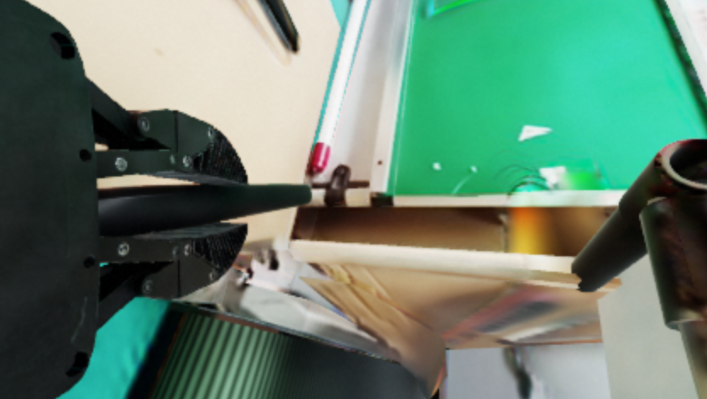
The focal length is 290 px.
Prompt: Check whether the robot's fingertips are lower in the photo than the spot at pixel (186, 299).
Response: No.

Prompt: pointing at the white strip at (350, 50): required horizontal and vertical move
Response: 5.8 centimetres right, 26.7 centimetres up.

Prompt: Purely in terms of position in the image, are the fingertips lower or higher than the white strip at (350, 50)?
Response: Lower.

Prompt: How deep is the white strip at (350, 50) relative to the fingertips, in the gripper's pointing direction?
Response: Approx. 33.5 centimetres.

